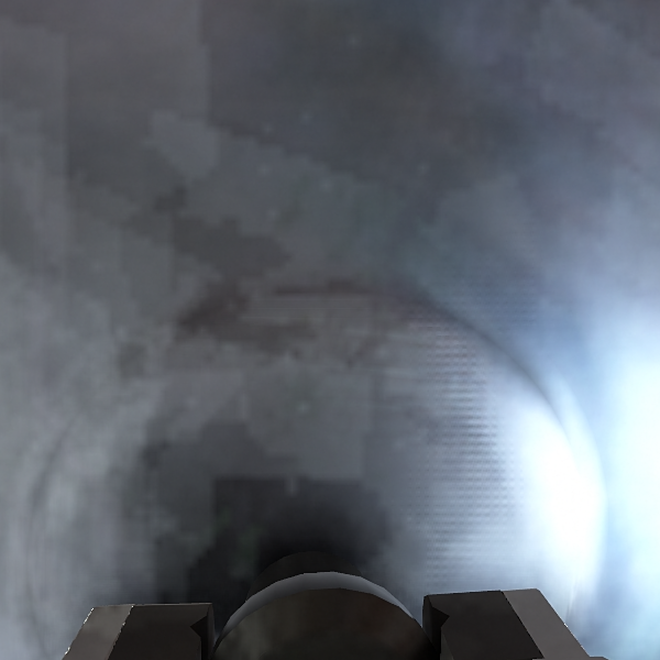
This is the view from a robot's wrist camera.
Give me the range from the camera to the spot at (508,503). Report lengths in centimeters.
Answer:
9.5 centimeters.
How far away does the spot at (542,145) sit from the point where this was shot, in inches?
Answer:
3.7 inches.
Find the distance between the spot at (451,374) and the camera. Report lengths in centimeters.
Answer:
9.1 centimeters.
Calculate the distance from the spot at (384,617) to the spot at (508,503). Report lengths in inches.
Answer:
1.3 inches.
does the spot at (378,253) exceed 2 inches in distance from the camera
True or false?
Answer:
True.
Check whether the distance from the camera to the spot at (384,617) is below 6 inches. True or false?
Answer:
True.
